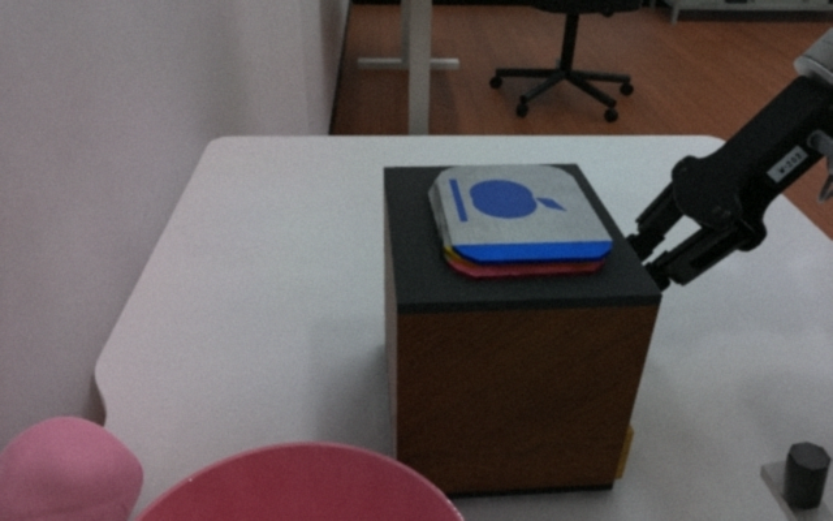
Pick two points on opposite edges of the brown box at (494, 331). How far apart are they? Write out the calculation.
Actual size ~ 12.7 cm
Endpoints: (385, 333), (653, 329)
Size in the image = sqrt((653 - 385)**2 + (333 - 329)**2) = 268 px
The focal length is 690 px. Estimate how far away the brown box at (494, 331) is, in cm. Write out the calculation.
Distance = focal length * actual size / size in the image = 690 * 12.7 / 268 = 32.7 cm
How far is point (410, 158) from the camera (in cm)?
75.5
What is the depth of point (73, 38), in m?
0.44
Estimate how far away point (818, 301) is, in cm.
54.3
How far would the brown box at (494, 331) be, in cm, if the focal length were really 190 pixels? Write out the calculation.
Distance = focal length * actual size / size in the image = 190 * 12.7 / 268 = 9.0 cm
